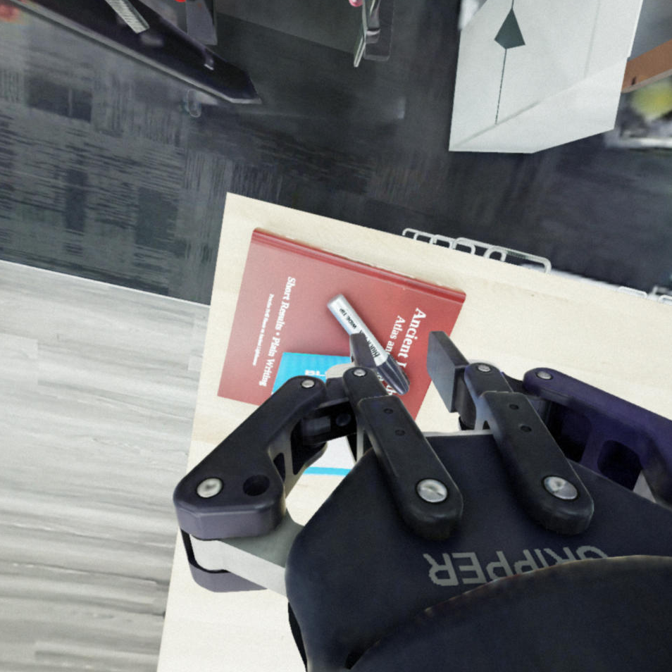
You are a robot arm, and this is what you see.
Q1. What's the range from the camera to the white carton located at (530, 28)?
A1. 0.749 m

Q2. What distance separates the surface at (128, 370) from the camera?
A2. 1.373 m

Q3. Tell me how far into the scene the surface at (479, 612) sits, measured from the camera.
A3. 0.037 m

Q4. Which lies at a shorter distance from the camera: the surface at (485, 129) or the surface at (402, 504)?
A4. The surface at (402, 504)

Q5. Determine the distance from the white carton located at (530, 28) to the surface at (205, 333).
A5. 1.270 m

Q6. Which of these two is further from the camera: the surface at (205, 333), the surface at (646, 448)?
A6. The surface at (205, 333)

